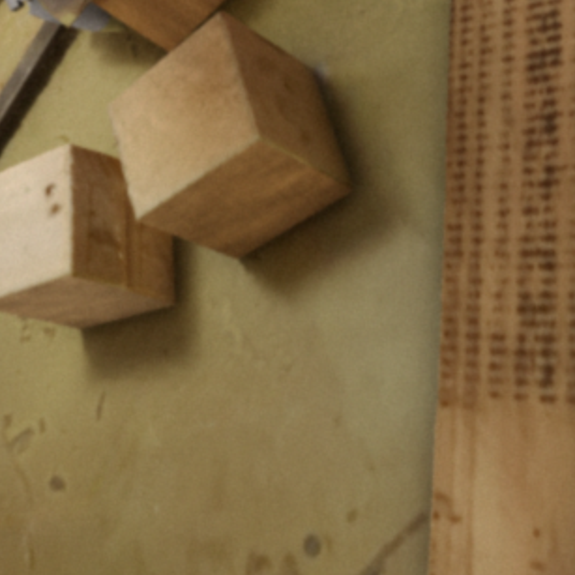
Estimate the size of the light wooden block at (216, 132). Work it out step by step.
Real span: about 10.9 cm
Edge pixels: (169, 52), (278, 235)
Apparent span = sqrt((278 - 169)^2 + (235 - 52)^2) = 213 px
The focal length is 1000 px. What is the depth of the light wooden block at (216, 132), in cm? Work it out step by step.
Depth = focal length * real span / apparent span = 1000 * 10.9 / 213 = 51.2 cm
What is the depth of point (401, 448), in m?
0.44
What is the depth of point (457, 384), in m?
0.41
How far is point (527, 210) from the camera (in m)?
0.41
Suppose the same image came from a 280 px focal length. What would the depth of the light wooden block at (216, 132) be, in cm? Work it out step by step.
Depth = focal length * real span / apparent span = 280 * 10.9 / 213 = 14.3 cm
